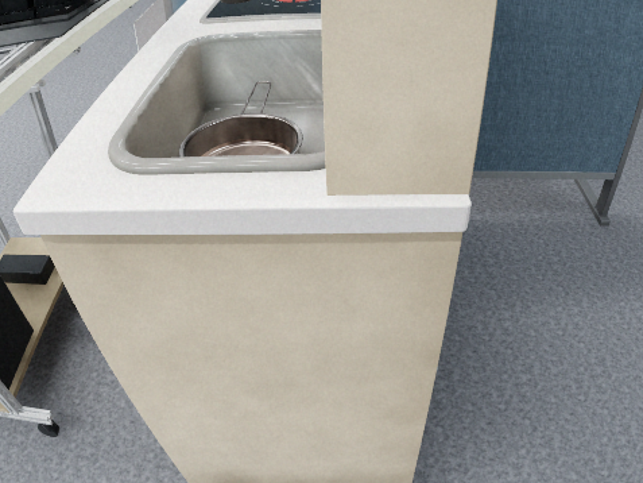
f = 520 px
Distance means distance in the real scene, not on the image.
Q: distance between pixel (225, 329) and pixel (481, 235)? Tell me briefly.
Around 0.954 metres, point to point.

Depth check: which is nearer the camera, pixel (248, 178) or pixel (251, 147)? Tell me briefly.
Pixel (248, 178) is closer to the camera.

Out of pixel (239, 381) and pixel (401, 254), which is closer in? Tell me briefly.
Should be pixel (401, 254).

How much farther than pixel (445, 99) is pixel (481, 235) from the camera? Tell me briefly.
Pixel (481, 235) sits 0.960 metres further back.

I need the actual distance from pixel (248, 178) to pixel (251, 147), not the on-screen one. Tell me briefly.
~0.151 metres

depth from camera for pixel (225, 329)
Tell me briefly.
Its depth is about 0.367 metres.

